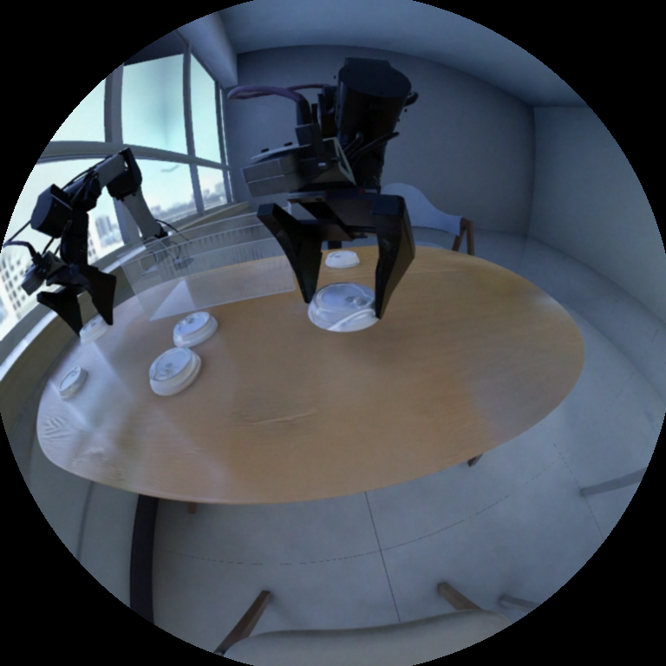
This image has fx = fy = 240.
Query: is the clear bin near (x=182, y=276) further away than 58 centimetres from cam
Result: no
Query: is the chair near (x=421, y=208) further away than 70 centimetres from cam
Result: yes
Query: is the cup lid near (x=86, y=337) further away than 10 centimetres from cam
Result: yes
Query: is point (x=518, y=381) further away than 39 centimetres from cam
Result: no
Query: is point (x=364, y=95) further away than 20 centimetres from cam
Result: no
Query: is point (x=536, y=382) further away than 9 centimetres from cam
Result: yes
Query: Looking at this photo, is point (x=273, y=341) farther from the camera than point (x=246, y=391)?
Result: yes
